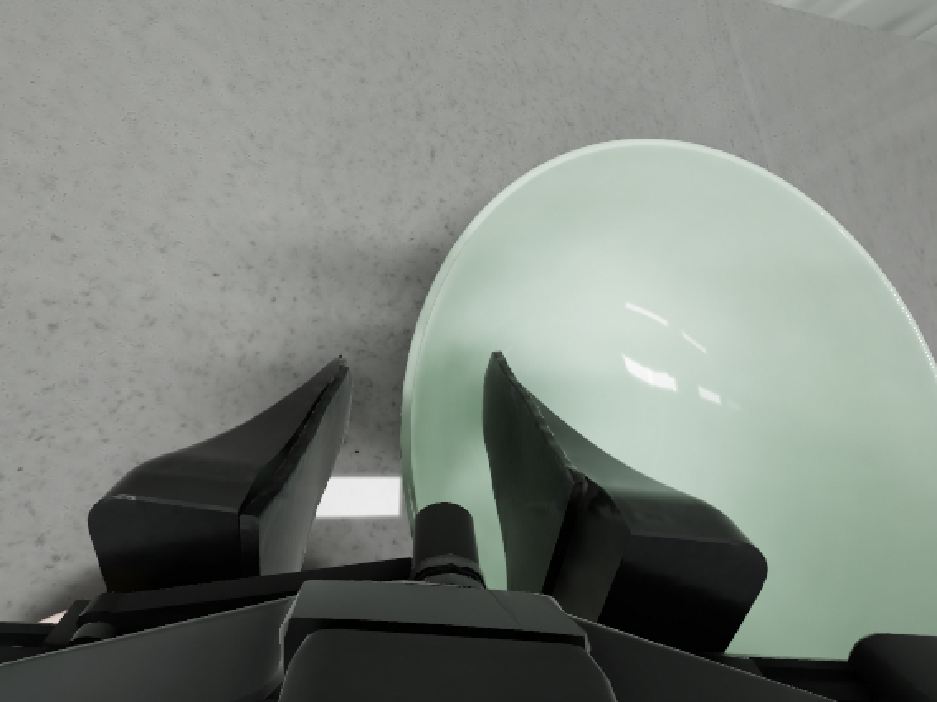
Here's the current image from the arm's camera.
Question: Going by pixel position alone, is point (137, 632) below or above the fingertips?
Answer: below

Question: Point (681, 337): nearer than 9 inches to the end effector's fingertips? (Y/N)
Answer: Y

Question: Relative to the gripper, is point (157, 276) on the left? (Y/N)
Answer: Y

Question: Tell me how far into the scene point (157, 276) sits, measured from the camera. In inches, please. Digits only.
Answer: 7.0

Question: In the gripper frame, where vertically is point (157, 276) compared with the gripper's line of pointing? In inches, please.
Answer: up 0.7

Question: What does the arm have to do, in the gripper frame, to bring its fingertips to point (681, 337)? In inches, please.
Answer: right 5.3, down 0.6 and forward 2.8

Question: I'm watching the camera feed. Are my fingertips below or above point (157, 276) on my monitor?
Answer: below

